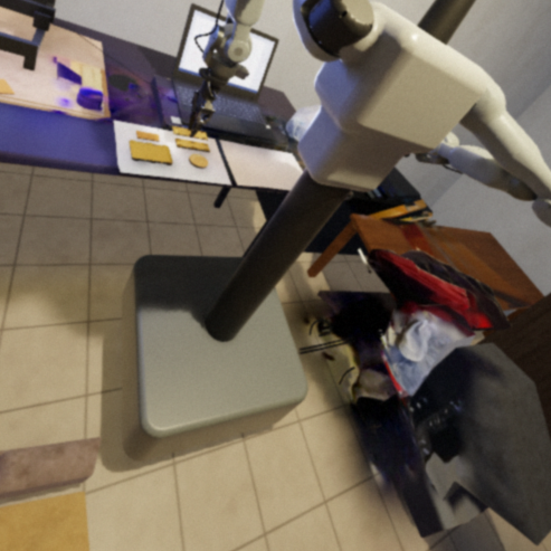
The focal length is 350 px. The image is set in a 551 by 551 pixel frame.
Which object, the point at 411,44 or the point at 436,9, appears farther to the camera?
the point at 436,9

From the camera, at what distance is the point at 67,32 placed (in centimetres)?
104.5

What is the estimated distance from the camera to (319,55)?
1.819 ft

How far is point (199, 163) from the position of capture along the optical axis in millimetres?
974

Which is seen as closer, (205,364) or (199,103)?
(199,103)

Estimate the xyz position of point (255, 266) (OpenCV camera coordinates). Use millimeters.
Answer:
(-57, -32, 1072)

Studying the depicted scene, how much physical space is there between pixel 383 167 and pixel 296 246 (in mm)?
323

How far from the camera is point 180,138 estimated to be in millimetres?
1011

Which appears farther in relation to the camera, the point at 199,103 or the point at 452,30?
the point at 199,103

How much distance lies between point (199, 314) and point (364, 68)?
102.3 centimetres

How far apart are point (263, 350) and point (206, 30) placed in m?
1.144

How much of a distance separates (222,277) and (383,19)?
1134mm

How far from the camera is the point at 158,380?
1.179m

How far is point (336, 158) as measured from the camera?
724 mm

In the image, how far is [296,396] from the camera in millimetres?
1367

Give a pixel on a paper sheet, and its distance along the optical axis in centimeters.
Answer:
[267,169], 113.5 centimeters

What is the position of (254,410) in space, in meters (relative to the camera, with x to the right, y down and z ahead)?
(-0.061, 0.391, 1.276)

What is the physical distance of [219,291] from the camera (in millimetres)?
1446
